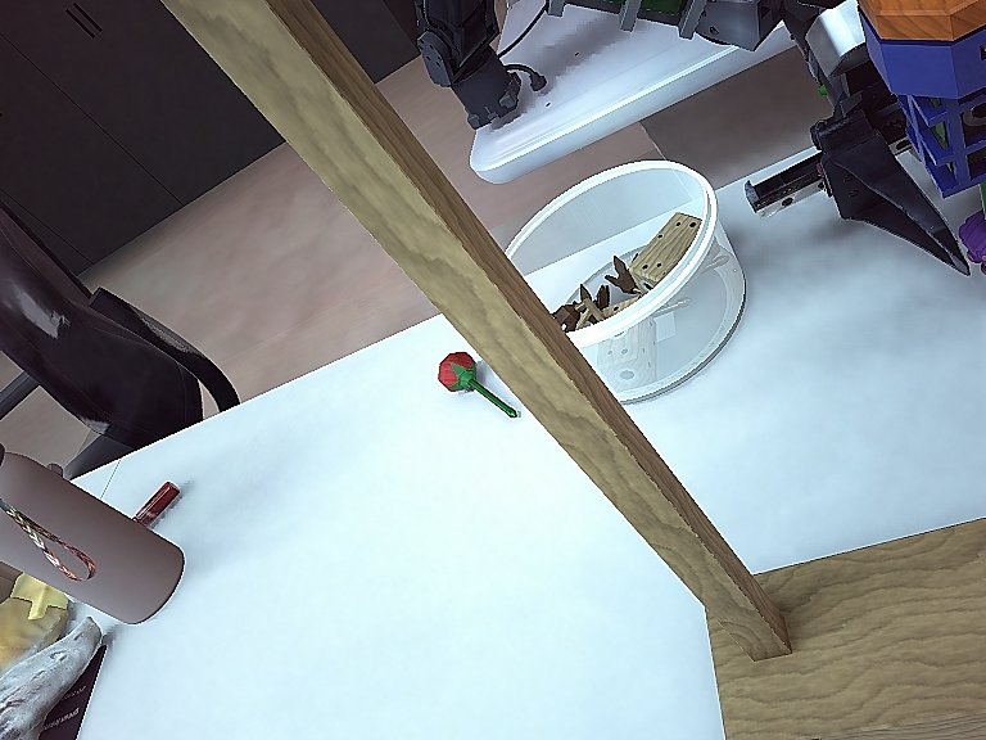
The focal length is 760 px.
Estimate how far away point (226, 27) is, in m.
0.137
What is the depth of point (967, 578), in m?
0.287
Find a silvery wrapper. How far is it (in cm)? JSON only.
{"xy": [23, 684], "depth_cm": 60.1}
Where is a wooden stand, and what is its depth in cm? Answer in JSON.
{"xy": [856, 655], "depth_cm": 29.1}
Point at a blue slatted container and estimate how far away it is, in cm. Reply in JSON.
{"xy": [917, 76], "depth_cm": 24.9}
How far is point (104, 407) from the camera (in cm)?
125.7
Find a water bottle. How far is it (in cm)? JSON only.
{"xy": [125, 558], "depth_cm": 60.8}
